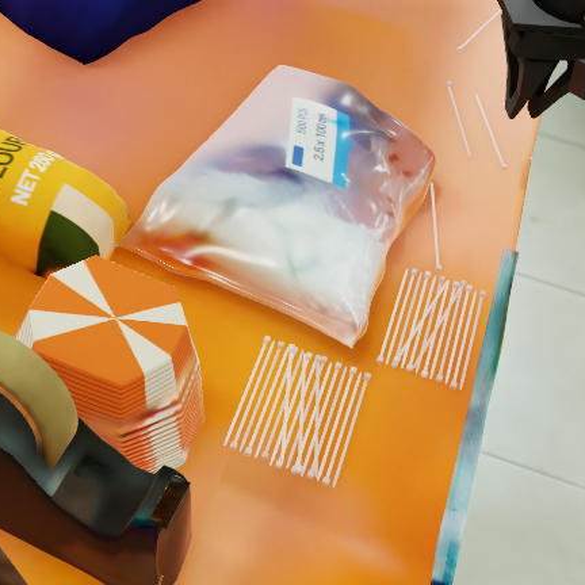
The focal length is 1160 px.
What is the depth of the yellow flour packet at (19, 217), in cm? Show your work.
True size ≈ 8.6 cm
Edge pixels: (0, 255), (53, 151)
Size in the image = √((53 - 0)² + (255 - 151)²) = 117 px
Depth = focal length × true size / size in the image = 1160 × 8.6 / 117 = 85.3 cm
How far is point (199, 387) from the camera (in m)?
0.726
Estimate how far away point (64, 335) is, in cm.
67.2
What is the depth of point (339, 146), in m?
0.865
